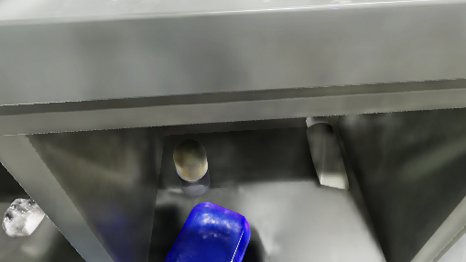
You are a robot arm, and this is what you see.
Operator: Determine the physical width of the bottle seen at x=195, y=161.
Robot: Probably around 1.3 inches.
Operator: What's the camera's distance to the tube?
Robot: Approximately 15.0 inches.
